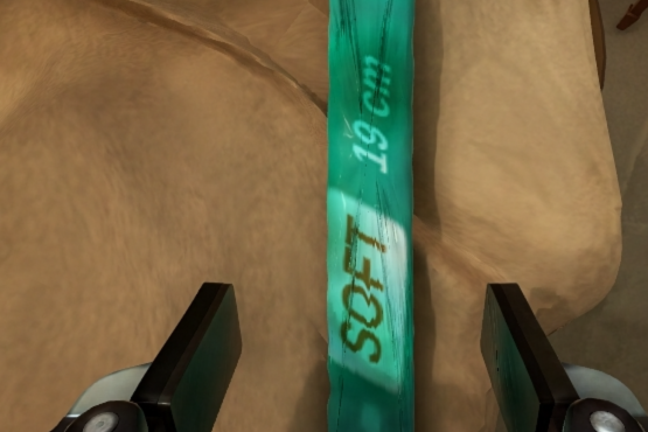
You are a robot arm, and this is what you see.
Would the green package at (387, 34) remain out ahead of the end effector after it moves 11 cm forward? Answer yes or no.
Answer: No.
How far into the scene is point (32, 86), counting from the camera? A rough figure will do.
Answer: ~19 cm.
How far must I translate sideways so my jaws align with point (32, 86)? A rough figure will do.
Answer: Left by 14 cm.
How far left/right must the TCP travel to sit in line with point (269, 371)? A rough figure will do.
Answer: Left by 4 cm.
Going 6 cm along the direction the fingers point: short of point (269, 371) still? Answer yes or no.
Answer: No.
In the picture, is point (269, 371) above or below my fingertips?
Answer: Below.
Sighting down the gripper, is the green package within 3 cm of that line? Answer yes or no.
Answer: No.
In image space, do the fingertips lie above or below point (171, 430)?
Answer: Above.
